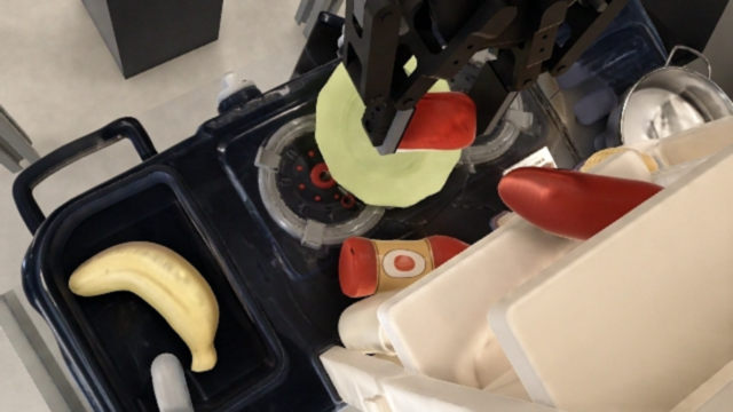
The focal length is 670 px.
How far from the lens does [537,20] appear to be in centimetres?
27.7

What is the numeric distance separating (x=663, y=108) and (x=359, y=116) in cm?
23.4

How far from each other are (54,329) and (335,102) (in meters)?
0.203

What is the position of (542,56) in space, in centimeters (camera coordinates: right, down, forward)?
(8.0, -6.8, 30.4)

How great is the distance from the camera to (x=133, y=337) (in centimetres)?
39.6

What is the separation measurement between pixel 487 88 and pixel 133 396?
26.6 cm

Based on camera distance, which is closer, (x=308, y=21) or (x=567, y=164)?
(x=567, y=164)

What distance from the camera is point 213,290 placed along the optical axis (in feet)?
1.350

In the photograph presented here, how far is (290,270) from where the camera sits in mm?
401

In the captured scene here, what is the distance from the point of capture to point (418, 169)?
16.52 inches

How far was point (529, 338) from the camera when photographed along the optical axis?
161 mm

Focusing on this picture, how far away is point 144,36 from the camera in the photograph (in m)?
0.809

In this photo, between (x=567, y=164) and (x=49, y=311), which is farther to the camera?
(x=567, y=164)

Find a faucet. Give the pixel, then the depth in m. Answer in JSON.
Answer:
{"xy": [175, 389], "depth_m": 0.338}

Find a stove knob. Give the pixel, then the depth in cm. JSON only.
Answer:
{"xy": [231, 86], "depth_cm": 41.4}

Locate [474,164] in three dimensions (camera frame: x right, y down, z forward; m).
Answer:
(0.071, -0.028, 0.443)

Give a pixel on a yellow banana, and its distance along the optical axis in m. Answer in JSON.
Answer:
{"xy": [174, 301], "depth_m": 0.375}

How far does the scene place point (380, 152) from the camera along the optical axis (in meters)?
0.336

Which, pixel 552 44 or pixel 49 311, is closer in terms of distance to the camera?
pixel 552 44
